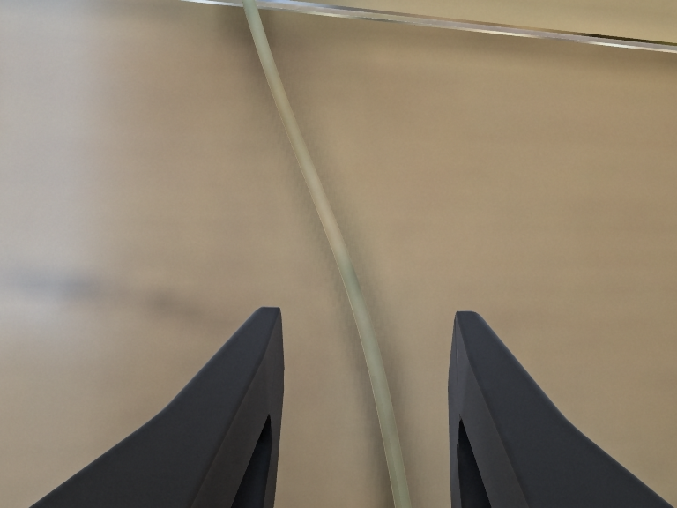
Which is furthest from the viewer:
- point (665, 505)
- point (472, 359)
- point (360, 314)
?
point (360, 314)

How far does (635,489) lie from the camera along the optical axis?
0.230 feet

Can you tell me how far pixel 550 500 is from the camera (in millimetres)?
68

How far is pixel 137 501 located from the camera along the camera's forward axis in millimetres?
68

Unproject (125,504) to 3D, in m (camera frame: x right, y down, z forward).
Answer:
(-0.017, 0.020, 0.067)

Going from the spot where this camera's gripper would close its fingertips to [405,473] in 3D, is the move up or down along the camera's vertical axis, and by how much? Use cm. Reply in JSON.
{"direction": "down", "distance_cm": 3.3}

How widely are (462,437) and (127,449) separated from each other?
4.7 centimetres

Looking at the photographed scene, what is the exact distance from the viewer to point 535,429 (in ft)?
0.263

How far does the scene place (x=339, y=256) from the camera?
0.549 ft

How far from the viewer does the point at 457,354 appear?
0.109m

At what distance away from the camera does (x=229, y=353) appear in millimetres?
98

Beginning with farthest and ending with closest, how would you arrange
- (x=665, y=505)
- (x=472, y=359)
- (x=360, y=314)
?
(x=360, y=314) > (x=472, y=359) > (x=665, y=505)

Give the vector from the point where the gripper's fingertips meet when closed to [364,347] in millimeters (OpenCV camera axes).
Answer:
(1, 6, 52)

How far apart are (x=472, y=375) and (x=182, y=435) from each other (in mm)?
34

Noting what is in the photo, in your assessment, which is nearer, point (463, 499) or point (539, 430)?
point (539, 430)

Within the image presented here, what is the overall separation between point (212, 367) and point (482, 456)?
0.031 metres

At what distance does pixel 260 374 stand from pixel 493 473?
2.9 centimetres

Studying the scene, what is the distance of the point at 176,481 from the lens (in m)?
0.071

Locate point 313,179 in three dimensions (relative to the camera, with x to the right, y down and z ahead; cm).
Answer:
(-0.5, -1.4, 16.5)

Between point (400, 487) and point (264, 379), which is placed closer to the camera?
point (264, 379)

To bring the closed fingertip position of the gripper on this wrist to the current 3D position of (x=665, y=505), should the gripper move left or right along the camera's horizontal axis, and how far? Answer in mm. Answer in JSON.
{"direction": "right", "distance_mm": 22}

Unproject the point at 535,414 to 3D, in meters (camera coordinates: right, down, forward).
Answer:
(0.019, 0.016, 0.083)

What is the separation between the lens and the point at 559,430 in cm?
8.0

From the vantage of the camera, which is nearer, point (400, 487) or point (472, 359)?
point (472, 359)

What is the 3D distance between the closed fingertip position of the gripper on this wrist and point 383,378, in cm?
5.4

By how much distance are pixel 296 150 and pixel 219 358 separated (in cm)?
7.5
